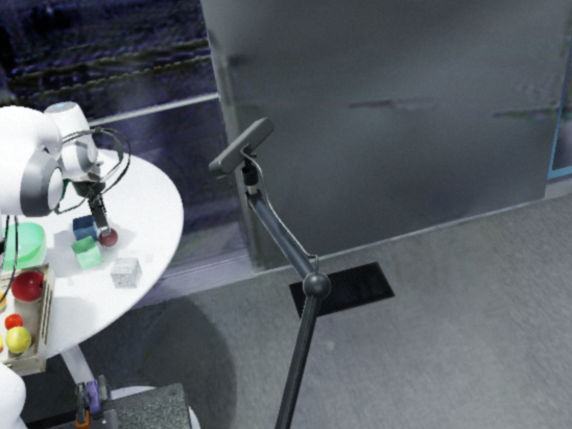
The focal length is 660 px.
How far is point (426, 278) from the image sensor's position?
9.882ft

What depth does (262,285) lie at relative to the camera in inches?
121.49

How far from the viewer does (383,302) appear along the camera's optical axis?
292.4 cm

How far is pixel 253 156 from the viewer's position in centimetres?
118.8

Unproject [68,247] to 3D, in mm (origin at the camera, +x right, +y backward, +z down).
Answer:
(-578, -1751, 89)

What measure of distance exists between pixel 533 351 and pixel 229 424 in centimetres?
123.8

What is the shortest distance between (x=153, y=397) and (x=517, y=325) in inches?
71.44

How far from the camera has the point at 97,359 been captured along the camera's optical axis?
2.836m

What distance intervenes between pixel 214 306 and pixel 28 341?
157.8 cm

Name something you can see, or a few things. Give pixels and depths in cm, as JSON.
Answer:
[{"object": "green block", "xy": [93, 258], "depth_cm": 167.0}, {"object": "grey patterned block", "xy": [123, 269], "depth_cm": 157.7}]

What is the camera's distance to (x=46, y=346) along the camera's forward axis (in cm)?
147.2

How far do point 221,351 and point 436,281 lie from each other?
101.3 centimetres

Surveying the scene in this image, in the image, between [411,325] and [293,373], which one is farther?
[411,325]

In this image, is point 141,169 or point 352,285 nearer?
point 141,169

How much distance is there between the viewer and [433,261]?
3.092 metres

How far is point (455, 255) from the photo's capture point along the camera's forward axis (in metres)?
3.109

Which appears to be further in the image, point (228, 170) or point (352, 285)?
point (352, 285)

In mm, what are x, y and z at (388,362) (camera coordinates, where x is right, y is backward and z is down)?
(415, -2664, 599)
